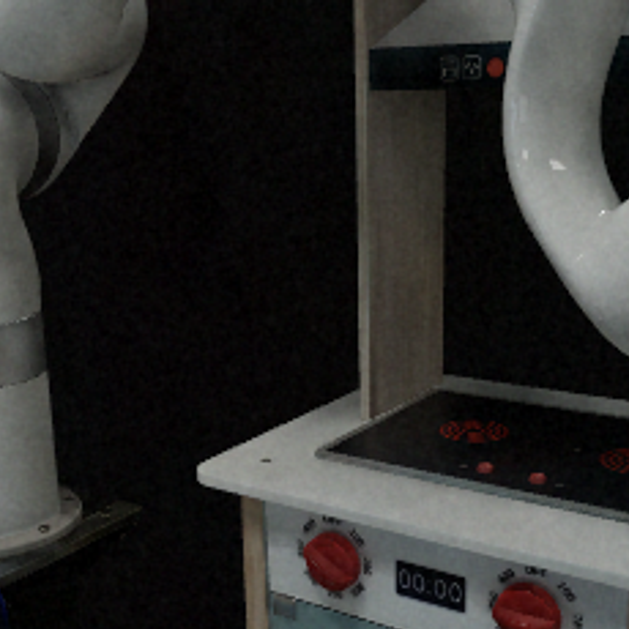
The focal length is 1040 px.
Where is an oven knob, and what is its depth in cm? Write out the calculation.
Location: (324, 551)
Endpoints: (318, 533), (345, 587)
Size in pixels = sqrt((345 - 318)^2 + (587 - 533)^2) = 60 px
Physical size: about 3.8 cm
Distance = focal length * physical size / size in pixels = 1040 * 3.8 / 60 = 65.9 cm
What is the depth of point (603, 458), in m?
0.696
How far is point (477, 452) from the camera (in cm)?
71.4
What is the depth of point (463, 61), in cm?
68.2
